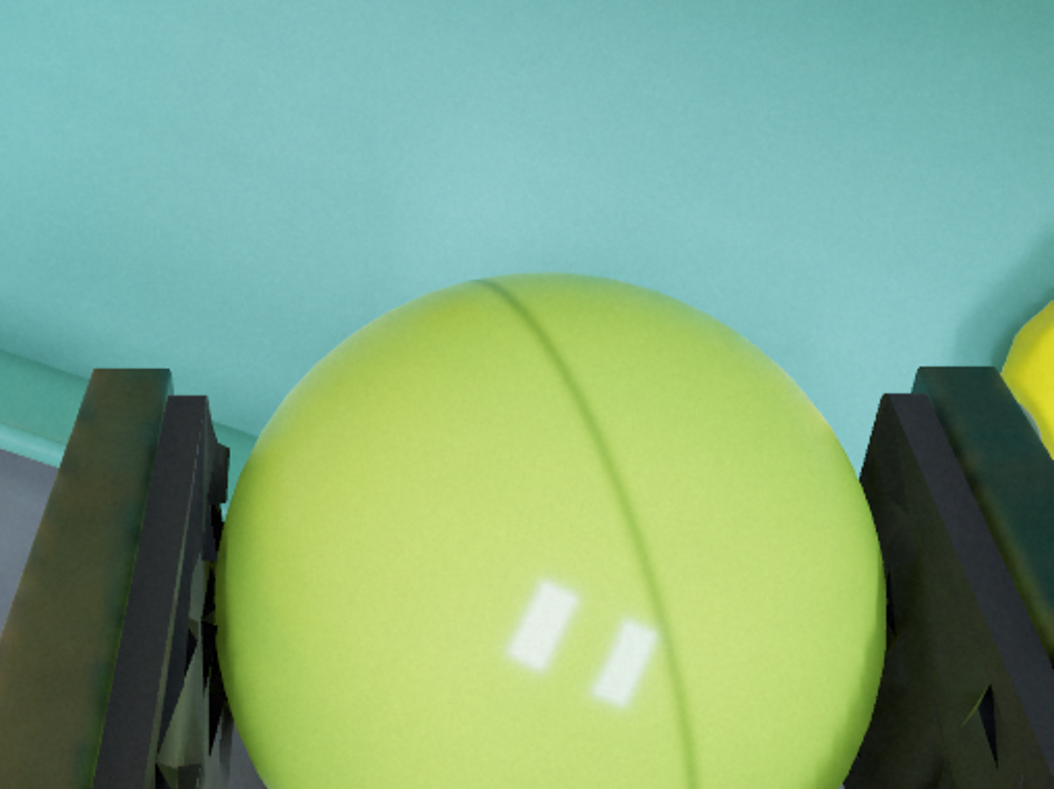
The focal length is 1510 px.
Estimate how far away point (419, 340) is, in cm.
7.1
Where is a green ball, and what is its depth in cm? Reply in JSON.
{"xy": [616, 653], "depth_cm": 6.2}
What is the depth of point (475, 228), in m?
0.18
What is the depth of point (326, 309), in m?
0.18
